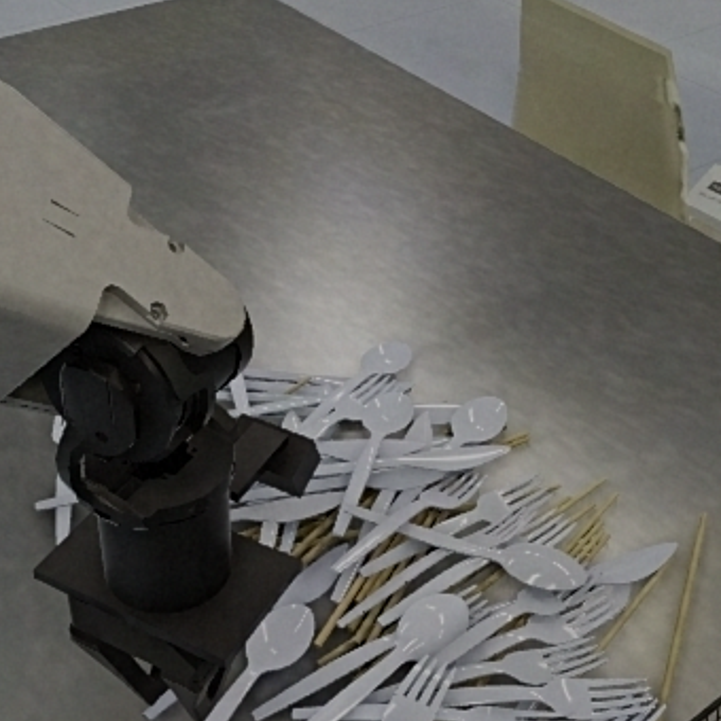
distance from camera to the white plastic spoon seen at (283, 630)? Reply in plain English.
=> The white plastic spoon seen at (283, 630) has a depth from the camera of 697 mm.
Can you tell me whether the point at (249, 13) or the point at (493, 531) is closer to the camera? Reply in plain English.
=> Weighing the point at (249, 13) against the point at (493, 531) for camera distance, the nearer is the point at (493, 531).
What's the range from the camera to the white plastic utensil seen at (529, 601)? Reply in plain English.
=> The white plastic utensil seen at (529, 601) has a depth from the camera of 709 mm.
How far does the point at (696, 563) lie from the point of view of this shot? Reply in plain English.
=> The point at (696, 563) appears at a camera distance of 752 mm.
